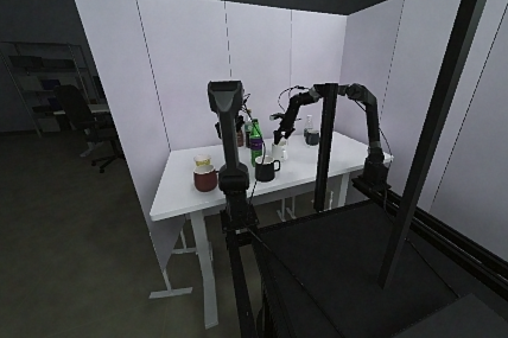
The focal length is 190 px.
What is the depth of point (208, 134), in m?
1.213
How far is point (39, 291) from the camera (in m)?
1.156
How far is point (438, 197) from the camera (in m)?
0.968
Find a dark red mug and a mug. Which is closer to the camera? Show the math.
Dark red mug: at (203, 184), depth ~ 72.5 cm
Mug: at (270, 171), depth ~ 80.5 cm
Comparison: 72.5 < 80.5
Answer: dark red mug
